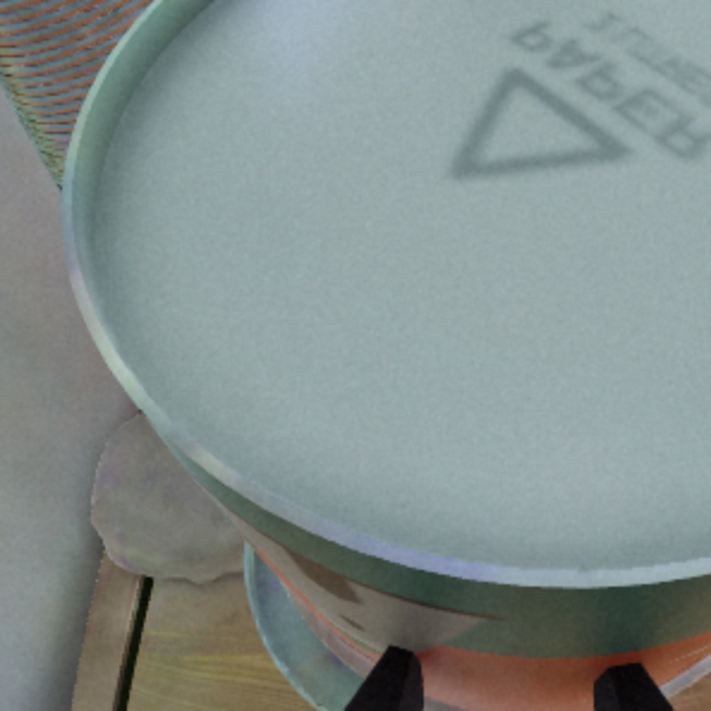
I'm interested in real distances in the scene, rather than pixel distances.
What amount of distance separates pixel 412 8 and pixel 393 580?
8.2cm

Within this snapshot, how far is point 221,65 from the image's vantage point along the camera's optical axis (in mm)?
95

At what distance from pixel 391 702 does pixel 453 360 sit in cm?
4.4

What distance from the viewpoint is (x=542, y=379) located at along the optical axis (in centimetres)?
6.1

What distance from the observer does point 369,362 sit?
0.07 m

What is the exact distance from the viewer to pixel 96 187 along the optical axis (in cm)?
8.5

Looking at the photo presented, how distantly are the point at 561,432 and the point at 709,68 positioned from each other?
5.8 cm

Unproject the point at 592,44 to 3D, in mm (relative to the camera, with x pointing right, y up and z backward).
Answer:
(32, 43, -83)

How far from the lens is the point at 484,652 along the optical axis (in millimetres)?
72

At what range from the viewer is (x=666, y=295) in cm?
6.3

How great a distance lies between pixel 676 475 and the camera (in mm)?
54

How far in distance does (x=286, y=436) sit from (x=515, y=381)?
0.02 meters

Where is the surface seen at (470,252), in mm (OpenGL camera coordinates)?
(12, 11, -70)

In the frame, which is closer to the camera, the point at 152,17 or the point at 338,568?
the point at 338,568

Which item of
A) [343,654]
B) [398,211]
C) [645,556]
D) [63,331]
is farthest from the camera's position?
[63,331]

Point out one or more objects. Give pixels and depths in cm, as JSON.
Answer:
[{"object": "orange paper cup", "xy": [410, 118], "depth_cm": 8.2}]

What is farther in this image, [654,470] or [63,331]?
[63,331]

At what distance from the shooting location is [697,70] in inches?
3.05
